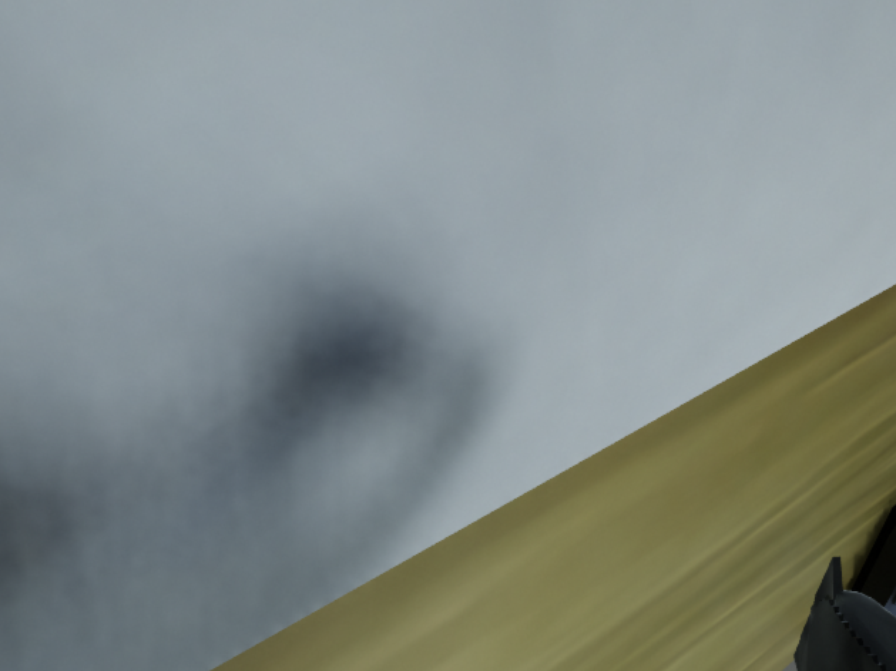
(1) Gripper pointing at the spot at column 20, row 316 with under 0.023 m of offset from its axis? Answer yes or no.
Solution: no
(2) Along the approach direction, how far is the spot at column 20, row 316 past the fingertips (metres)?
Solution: roughly 0.006 m
